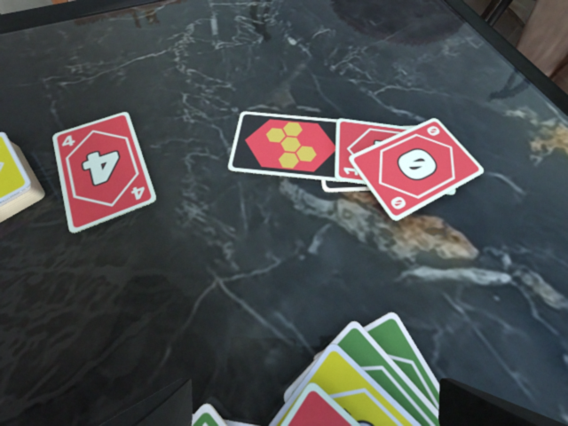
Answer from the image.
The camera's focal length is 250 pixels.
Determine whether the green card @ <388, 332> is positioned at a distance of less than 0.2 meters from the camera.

Yes.

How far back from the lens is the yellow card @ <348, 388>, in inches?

5.0 inches.

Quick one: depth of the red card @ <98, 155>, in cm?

18.0 centimeters.

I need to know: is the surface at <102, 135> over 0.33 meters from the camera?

No.

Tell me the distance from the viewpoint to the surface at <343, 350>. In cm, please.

13.5 centimeters.

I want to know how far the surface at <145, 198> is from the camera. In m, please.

0.169 meters.

